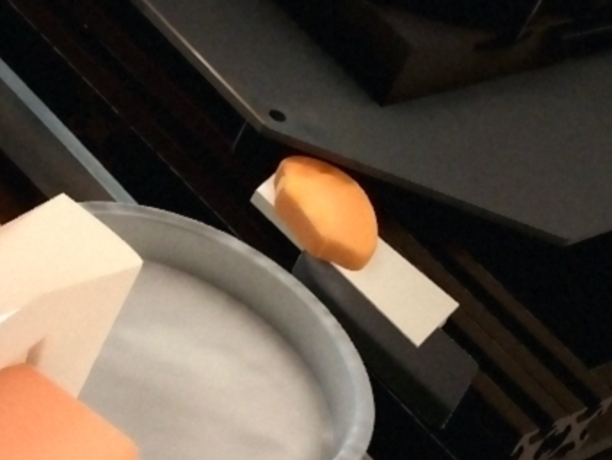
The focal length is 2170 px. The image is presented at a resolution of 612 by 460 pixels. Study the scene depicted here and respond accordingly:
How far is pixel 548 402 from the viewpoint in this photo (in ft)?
1.719

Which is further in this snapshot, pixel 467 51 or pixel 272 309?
pixel 467 51

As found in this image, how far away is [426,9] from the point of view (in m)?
0.569

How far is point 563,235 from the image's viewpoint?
55.6 cm

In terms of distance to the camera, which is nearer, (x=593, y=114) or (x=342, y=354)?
(x=342, y=354)

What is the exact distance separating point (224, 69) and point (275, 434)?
0.216m

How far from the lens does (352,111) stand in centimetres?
55.9

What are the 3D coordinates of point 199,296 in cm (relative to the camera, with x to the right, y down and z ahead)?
(-1.8, 1.1, 36.7)

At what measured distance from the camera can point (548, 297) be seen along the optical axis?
63.7 cm

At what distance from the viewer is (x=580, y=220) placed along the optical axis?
1.851 feet

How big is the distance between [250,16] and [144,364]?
0.787ft

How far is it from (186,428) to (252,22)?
24.8 cm

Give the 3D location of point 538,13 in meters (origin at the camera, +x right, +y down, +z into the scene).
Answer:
(0.064, -0.060, 0.601)

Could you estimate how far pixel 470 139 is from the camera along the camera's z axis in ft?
1.878

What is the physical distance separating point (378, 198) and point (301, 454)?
9.03 inches

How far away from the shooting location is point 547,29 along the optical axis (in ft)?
1.973

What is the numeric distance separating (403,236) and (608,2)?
106mm

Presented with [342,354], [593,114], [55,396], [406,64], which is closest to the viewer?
[55,396]

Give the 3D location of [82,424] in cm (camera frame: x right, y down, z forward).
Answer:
(-2.3, 2.0, 22.0)

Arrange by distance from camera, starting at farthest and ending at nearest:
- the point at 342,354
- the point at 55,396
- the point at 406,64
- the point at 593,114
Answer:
the point at 593,114, the point at 406,64, the point at 342,354, the point at 55,396

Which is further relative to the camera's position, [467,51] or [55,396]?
[467,51]

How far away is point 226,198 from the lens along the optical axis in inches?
21.98

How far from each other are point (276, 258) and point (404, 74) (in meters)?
0.059
